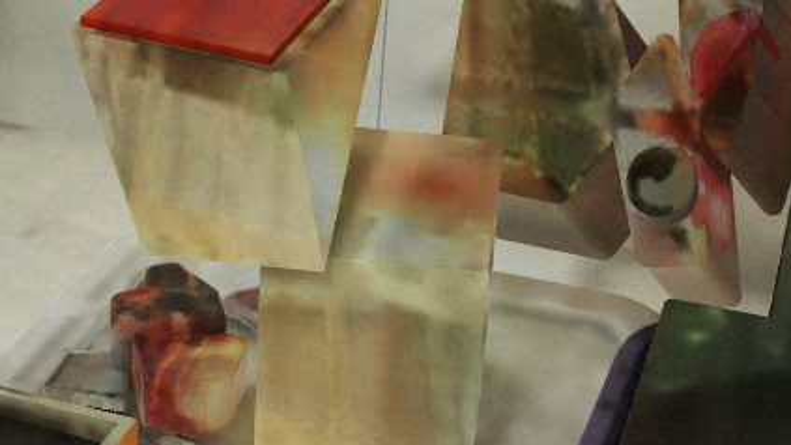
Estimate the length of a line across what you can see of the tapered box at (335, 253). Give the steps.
True span ≈ 14.6 cm
Edges: (144, 253), (493, 253)
Apparent span = 493 − 144 = 349 px
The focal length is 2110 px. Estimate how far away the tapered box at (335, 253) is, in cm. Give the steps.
Distance = focal length × true span ÷ apparent span = 2110 × 14.6 ÷ 349 = 88.3 cm
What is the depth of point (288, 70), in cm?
83.9
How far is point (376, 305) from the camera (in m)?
0.890
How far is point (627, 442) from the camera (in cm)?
90.9
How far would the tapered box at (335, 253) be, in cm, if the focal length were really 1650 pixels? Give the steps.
Distance = focal length × true span ÷ apparent span = 1650 × 14.6 ÷ 349 = 69.0 cm
